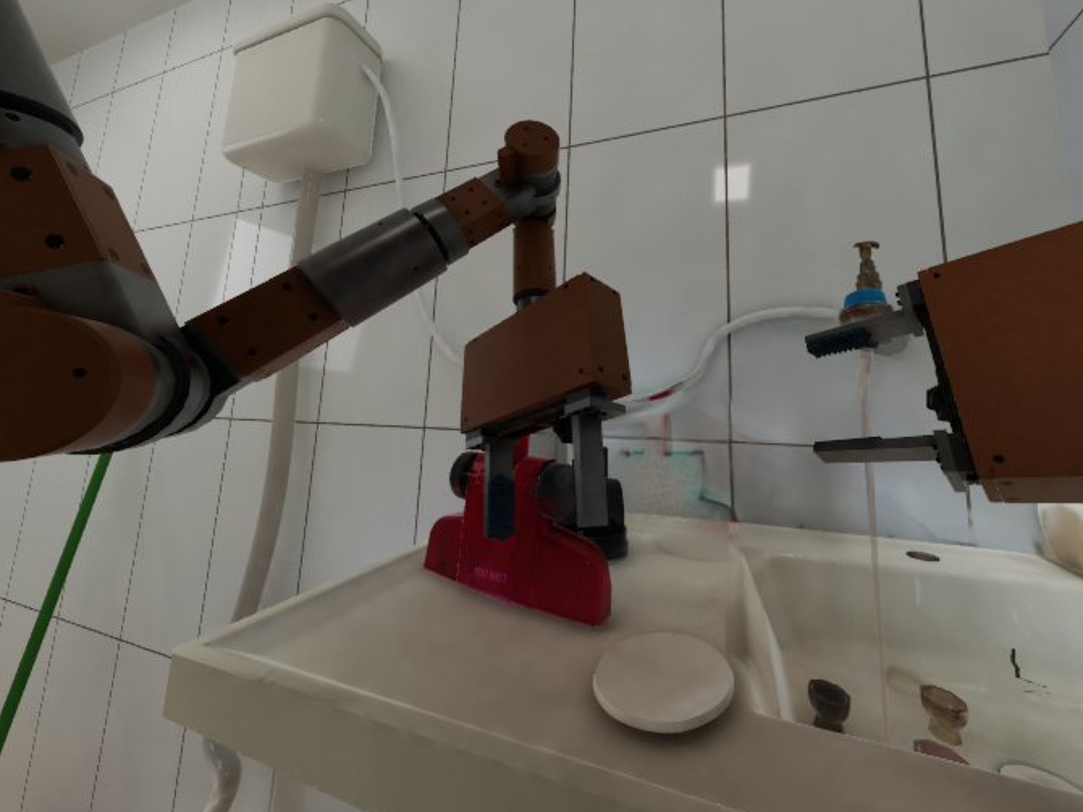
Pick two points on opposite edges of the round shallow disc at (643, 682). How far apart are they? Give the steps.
True size: about 9.3 cm
Edges: (593, 682), (733, 682)
Size in the image = 733 - 593 = 140 px
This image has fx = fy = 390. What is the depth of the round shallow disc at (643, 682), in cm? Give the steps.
Distance = focal length * true size / size in the image = 390 * 9.3 / 140 = 25.9 cm
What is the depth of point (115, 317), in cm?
19.5
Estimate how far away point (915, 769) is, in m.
0.213
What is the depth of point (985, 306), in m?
0.252
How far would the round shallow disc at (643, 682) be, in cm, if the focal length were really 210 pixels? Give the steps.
Distance = focal length * true size / size in the image = 210 * 9.3 / 140 = 14.0 cm
